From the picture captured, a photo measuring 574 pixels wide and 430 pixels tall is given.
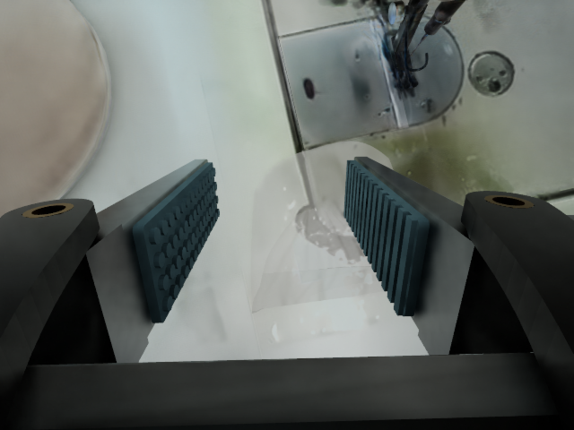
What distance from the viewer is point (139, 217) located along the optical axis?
5.7cm

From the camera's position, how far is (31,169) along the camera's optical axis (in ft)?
0.486

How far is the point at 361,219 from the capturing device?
92 mm

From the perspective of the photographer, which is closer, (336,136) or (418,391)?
(418,391)

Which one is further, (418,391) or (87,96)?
(87,96)

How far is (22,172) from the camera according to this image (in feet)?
0.483

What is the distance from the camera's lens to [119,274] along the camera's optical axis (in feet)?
0.162

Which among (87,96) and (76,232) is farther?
(87,96)

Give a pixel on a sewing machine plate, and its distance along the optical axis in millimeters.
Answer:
(343, 76), 168 millimeters

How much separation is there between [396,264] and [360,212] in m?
0.031

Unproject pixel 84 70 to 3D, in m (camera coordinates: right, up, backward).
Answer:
(-0.103, 0.073, -0.153)

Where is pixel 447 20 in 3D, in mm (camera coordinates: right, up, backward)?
(66, 80, -124)

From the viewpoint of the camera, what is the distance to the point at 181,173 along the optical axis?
88 mm

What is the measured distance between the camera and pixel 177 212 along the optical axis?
68 mm

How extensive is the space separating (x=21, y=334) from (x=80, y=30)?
18.6cm

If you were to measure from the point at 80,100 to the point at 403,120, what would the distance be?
0.558 ft

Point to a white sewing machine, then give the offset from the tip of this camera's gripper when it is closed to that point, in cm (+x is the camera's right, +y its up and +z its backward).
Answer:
[404, 13], offset (5.7, 8.5, -2.7)

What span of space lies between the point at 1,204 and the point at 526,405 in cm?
20.3

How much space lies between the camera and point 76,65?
151 mm
